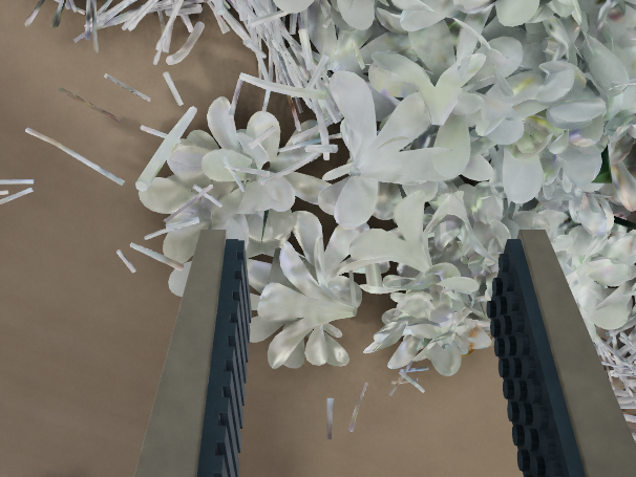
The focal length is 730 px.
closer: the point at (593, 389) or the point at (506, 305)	point at (593, 389)
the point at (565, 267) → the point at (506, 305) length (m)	0.077
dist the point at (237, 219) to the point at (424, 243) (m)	0.046
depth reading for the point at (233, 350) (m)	0.103
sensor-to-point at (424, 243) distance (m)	0.172
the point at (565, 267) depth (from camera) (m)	0.189
